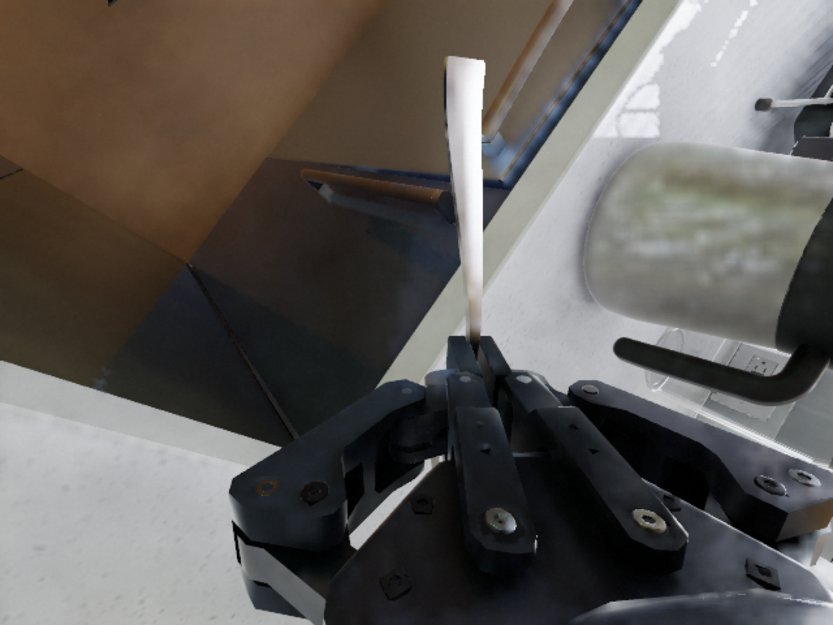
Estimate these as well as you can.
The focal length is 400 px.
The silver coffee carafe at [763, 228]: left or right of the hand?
right

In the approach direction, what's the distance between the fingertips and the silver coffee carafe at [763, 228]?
0.092 m

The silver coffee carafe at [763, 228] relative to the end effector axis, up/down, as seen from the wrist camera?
up: 0.041 m

